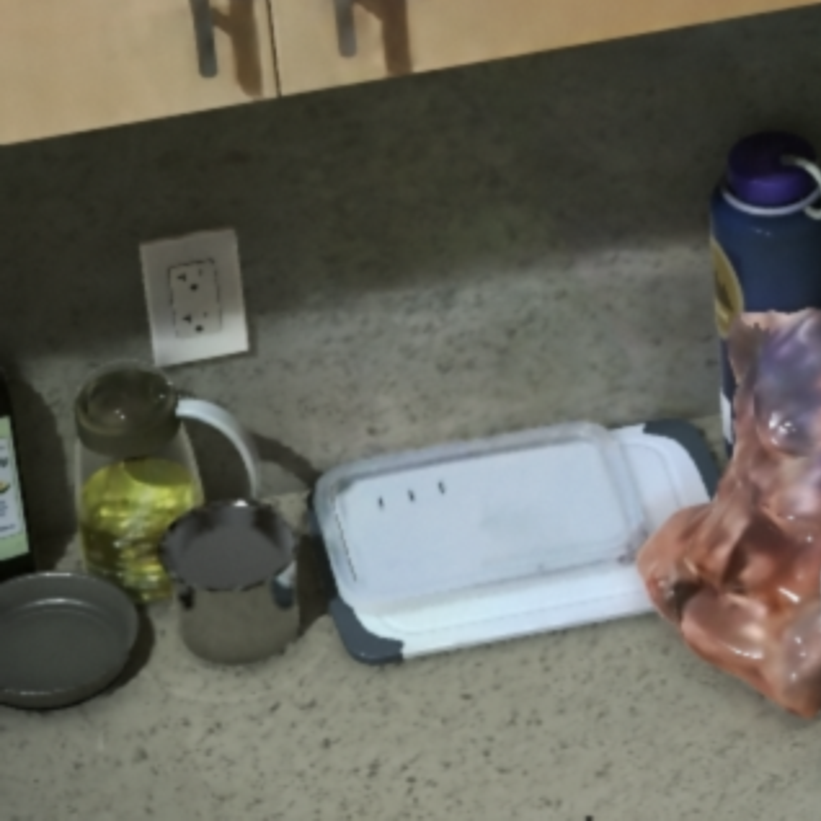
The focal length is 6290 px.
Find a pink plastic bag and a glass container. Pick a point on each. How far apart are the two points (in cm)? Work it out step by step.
Pink plastic bag: pixel (786, 396), depth ≈ 453.3 cm
Glass container: pixel (145, 471), depth ≈ 453.7 cm
Difference across the image ≈ 46.5 cm
Depth difference = 453.7 - 453.3 = 0.4 cm
Total distance = sqrt(difference across the image^2 + depth difference^2) = sqrt(46.5^2 + 0.4^2) = 46.5 cm
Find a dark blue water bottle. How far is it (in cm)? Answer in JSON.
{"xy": [757, 225], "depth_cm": 453.1}
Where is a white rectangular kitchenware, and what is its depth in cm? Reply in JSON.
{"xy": [424, 633], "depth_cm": 456.0}
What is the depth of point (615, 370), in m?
4.71
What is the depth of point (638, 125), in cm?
457.2
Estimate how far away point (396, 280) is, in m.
4.60
